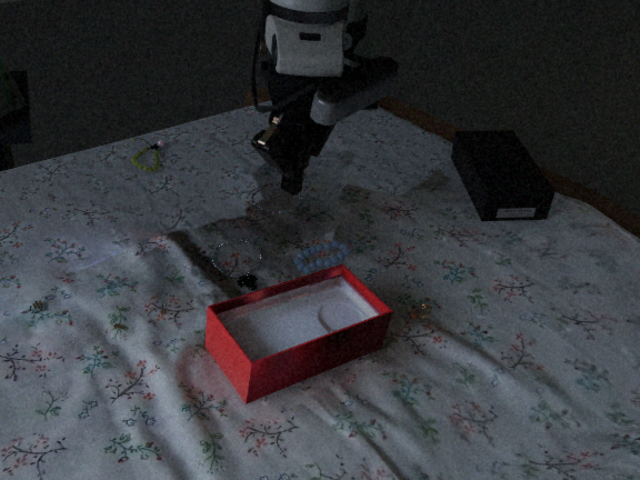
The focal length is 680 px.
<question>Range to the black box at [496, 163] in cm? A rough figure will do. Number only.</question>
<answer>103</answer>
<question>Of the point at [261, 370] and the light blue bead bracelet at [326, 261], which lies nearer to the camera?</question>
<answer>point at [261, 370]</answer>
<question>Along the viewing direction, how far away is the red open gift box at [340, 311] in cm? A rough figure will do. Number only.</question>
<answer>77</answer>
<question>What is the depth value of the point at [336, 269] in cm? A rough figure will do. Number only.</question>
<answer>80</answer>
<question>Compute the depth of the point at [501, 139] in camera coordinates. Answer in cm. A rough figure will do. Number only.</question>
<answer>109</answer>
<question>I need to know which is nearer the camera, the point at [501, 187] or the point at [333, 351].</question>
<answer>point at [333, 351]</answer>
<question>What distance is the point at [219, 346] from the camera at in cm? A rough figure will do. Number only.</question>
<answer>71</answer>
